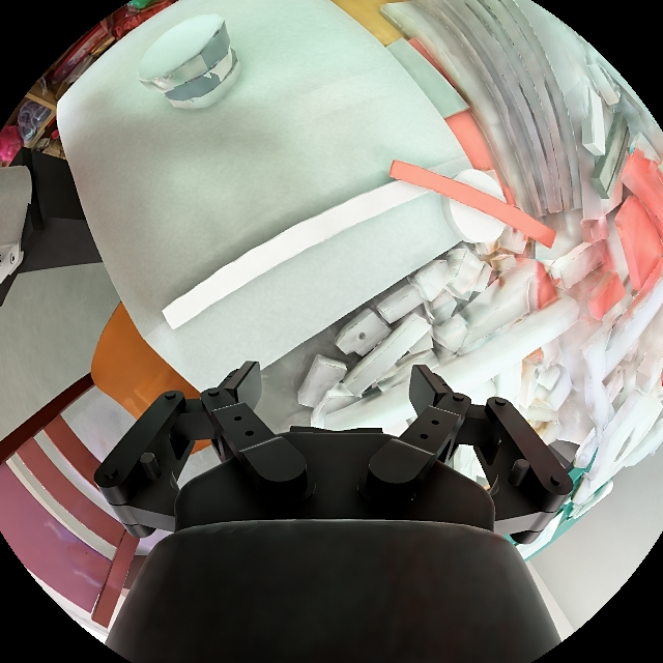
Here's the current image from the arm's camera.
The gap between the jaw tips and the white disc located at 195,64 is about 26.0cm.
Reaching the thin salmon-red strip located at 424,175 means the fingers travel 7.4cm right, 14.1cm up and 7.6cm forward.
Along the gripper's pointing direction, the long white foam rod located at 469,366 lies ahead of the fingertips by 6.5cm.
The horizontal offset in the image from the tool tip to the long white bar located at 326,222 is 0.7cm left.
